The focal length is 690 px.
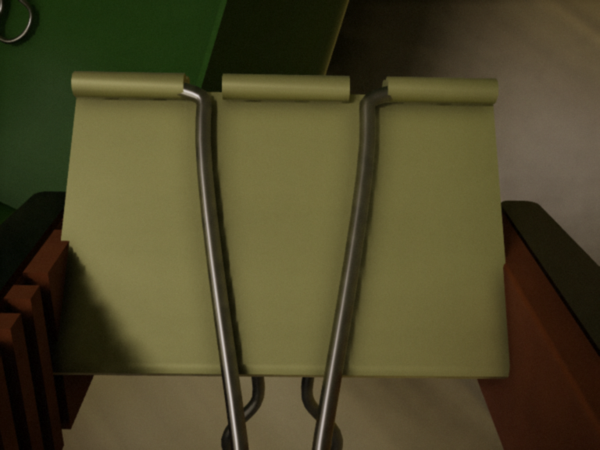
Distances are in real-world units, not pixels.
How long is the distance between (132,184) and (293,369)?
2.2cm

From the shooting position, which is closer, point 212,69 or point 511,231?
point 511,231

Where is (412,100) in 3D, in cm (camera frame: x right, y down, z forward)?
(1.0, -1.2, 6.4)

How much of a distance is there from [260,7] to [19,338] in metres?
0.084

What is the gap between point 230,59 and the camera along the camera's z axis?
0.117 m

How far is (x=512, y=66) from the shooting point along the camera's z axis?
224 millimetres

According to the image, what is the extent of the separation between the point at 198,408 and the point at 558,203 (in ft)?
0.505

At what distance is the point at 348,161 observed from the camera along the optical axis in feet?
0.207

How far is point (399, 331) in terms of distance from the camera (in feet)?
0.193

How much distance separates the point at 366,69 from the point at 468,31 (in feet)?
0.121

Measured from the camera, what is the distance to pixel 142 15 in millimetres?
187

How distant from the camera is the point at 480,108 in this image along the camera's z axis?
0.065 metres

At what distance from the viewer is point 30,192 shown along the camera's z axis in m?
0.203

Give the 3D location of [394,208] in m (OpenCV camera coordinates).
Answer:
(0.009, -0.001, 0.062)

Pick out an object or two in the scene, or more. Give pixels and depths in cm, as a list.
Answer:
- olive-yellow binder clip [392, 255]: 6.1 cm

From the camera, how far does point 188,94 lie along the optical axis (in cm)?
6.3
